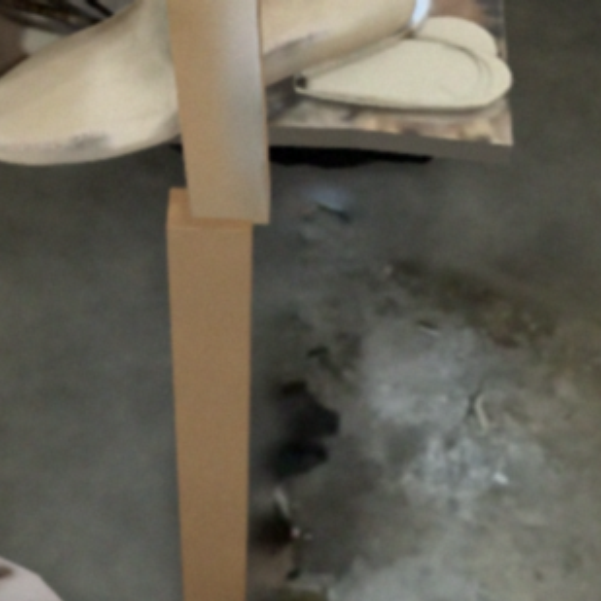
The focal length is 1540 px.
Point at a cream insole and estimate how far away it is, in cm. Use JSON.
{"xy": [454, 34], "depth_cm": 87.0}
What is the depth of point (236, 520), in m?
1.04
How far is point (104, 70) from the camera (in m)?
0.79
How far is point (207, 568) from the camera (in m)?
1.09
